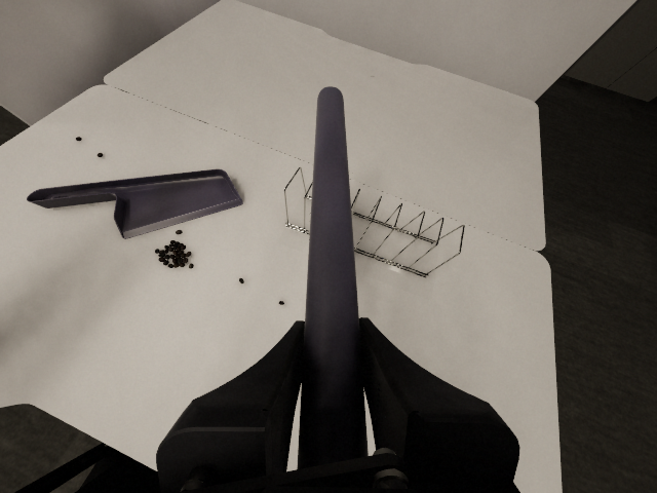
Q: Which is further into the scene, the purple grey brush located at x=335, y=278 or the point at x=216, y=110? Tell me briefly.
A: The point at x=216, y=110, by depth.
Q: How far from the camera would you say the purple grey dustpan located at x=211, y=187 is? (in meters) Tell me briefly.
A: Approximately 0.421 metres.
Q: Which sits further from the lens, the point at x=386, y=423 or the point at x=449, y=366? Tell me briefly.
A: My answer is the point at x=449, y=366.
Q: What distance separates the point at x=81, y=212 from the camera? (in meters) Tell me briefly.
A: Close to 0.382 metres.
Q: distance from camera to the point at x=314, y=454? (in meters) Tell me briefly.
A: That's 0.072 metres.
Q: Answer this for the image: the point at x=164, y=169 closer to the camera than the point at x=498, y=467? Return a boolean.
A: false
Q: Taking depth into account, what's the distance between the point at x=81, y=212 and the purple grey dustpan located at x=211, y=187? (in meters) Tell me briefly.
A: The distance is about 0.243 metres.
